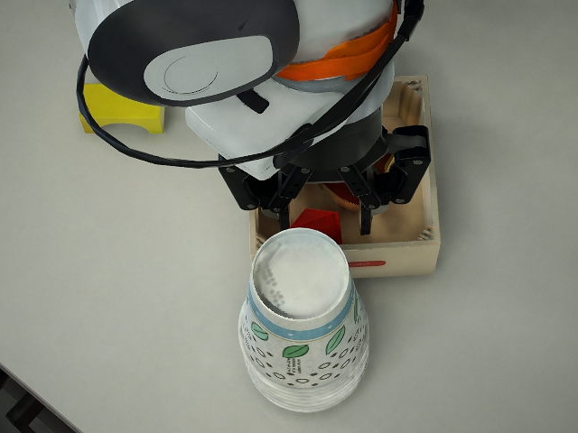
Not the pixel distance, the real one: how far is the point at (454, 355) from the point at (104, 145)?
Options: 0.093 m | 0.170 m | 0.310 m
Answer:
0.310 m
Tell me the distance from the viewpoint to the point at (80, 251).
Options: 1.001 m | 1.820 m
Answer:
1.001 m
Please verify whether the lens is less than 0.7 m from the point at (313, 407).
Options: Yes | No
Answer:
No
depth of the point at (139, 174)
Options: 1.022 m | 1.448 m
Answer:
1.022 m
How much distance separates the camera from the point at (282, 399)?
Options: 0.423 m | 0.931 m | 1.383 m | 0.627 m
Answer:
0.931 m
